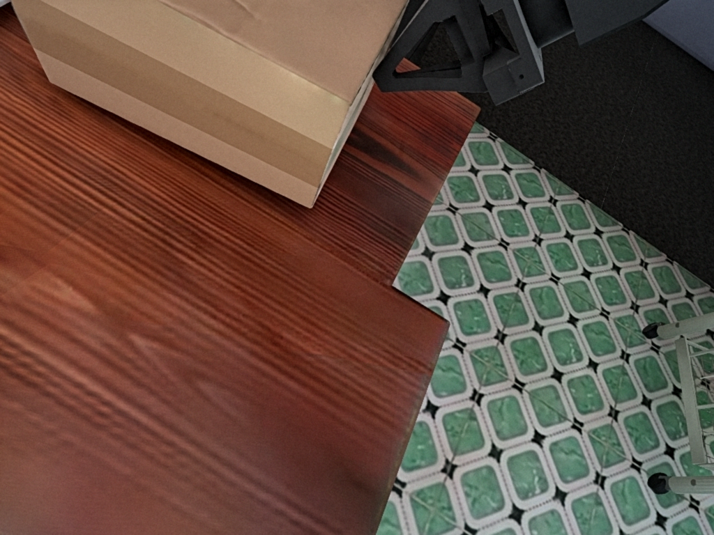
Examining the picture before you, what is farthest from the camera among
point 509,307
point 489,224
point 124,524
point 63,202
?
point 489,224

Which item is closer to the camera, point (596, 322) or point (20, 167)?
point (20, 167)

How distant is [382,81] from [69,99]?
23.7 centimetres

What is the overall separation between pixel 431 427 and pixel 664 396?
61.5 centimetres

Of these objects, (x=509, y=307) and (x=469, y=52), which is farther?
(x=509, y=307)

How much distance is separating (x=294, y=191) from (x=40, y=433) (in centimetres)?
21.3

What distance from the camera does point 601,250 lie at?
1.170 meters

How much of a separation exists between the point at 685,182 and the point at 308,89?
1601 millimetres

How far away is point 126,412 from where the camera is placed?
0.262 metres

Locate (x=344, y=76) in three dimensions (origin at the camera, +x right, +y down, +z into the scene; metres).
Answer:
(-0.007, -0.108, 0.250)

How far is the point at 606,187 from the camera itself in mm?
1282

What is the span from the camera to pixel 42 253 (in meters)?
0.284

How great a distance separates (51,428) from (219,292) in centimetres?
12.1

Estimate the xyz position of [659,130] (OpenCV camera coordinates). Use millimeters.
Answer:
(1023, -464, 1491)

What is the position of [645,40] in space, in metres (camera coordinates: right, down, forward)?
(1.130, -0.893, 1.726)

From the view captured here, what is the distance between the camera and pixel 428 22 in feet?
0.852

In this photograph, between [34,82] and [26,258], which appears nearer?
[26,258]

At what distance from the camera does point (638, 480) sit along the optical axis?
3.024ft

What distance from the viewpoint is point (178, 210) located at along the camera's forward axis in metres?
0.324

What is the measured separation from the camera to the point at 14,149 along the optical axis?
0.306m

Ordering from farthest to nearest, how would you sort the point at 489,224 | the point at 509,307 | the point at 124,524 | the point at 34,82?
the point at 489,224, the point at 509,307, the point at 34,82, the point at 124,524

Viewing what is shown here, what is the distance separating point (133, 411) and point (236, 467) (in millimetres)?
70

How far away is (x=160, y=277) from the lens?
11.82 inches
